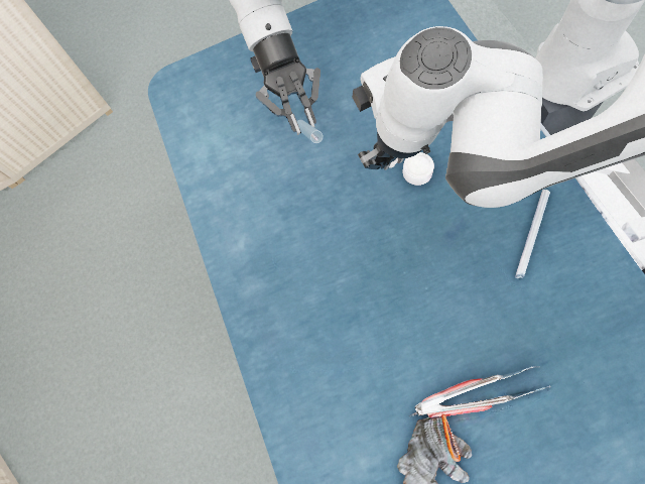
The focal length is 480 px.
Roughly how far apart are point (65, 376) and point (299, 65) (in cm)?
139.6

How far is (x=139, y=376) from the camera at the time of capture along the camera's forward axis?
163.1 centimetres

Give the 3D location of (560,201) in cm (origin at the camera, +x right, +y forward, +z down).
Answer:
(46.3, 93.9, -7.9)

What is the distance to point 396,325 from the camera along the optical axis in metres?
0.88

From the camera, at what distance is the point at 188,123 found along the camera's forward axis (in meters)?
1.08

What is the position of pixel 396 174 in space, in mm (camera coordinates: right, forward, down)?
(152, 990, -138)

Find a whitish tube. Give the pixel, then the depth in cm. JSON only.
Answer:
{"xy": [526, 258], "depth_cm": 89.0}

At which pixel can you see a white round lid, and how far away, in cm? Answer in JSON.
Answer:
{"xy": [421, 165], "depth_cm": 95.9}

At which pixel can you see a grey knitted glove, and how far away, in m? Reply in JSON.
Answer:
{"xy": [440, 444], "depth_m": 0.784}

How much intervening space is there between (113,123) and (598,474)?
6.635 feet

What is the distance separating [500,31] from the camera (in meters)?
2.01

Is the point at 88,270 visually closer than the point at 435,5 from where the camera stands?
No

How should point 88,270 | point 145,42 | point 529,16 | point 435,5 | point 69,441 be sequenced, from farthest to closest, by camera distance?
point 145,42 > point 529,16 > point 88,270 > point 69,441 > point 435,5

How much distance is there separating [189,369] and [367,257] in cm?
96.6

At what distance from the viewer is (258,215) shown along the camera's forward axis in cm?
98.5

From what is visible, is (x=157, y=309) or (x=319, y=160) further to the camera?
(x=157, y=309)

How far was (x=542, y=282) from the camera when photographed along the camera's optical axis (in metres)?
0.89

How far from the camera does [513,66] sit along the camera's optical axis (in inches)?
20.42

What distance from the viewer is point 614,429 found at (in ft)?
2.60

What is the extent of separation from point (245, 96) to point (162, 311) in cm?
93.2
